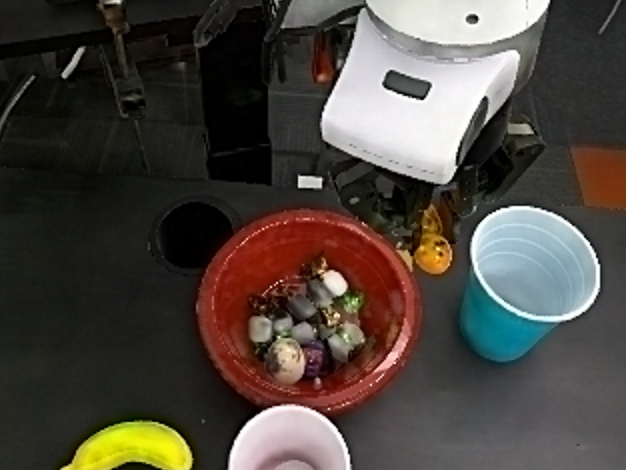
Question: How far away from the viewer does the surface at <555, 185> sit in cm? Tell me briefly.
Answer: 164.5 cm, roughly.

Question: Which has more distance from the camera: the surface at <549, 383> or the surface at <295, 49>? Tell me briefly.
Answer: The surface at <295, 49> is deeper.

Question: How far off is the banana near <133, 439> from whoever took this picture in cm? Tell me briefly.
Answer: Maybe 54.2 cm.

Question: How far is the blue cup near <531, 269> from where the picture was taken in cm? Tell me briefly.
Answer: It's about 60.7 cm away.

